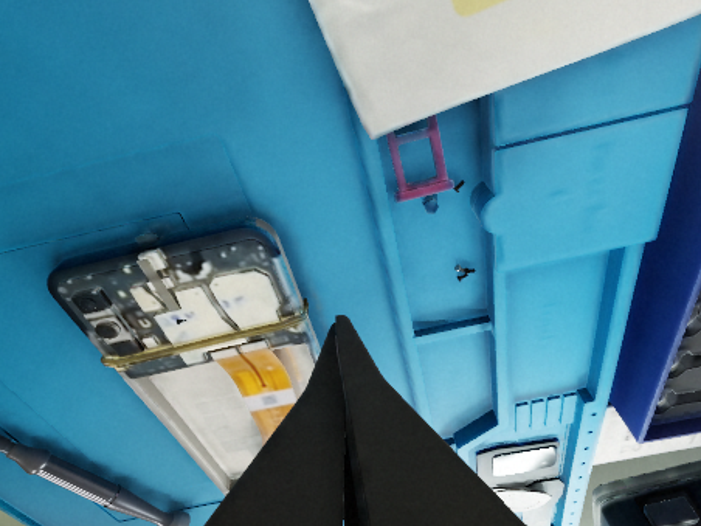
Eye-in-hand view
Query: Of the grey screwdriver at (93, 489) and the pink sim tray at (400, 194), which sits deeper in the scene?
Result: Comparing the pink sim tray at (400, 194) and the grey screwdriver at (93, 489), the more distant object is the grey screwdriver.
Query: Of pixel (76, 41) and the disassembled phone at (242, 363), which sits deeper in the scene?
Result: Comparing the disassembled phone at (242, 363) and pixel (76, 41), the more distant object is the disassembled phone at (242, 363).
Query: Of pixel (542, 450) and pixel (352, 376), which sits deeper in the scene?
Result: Comparing pixel (352, 376) and pixel (542, 450), the more distant object is pixel (542, 450).
Query: Of pixel (543, 2) and pixel (633, 152), which sits deeper in the scene?
Result: Comparing pixel (633, 152) and pixel (543, 2), the more distant object is pixel (633, 152).
